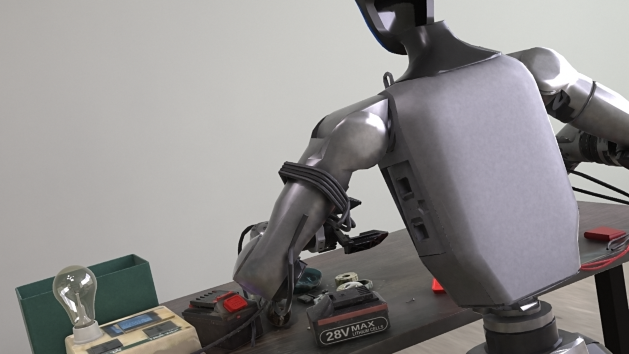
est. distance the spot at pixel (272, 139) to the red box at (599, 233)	157cm
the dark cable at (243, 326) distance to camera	97cm
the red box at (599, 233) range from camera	114cm
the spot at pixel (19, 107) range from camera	219cm
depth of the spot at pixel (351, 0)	266cm
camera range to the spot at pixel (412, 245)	135cm
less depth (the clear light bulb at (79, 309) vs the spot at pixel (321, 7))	The clear light bulb at (79, 309)
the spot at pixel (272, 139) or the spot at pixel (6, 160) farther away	The spot at pixel (272, 139)
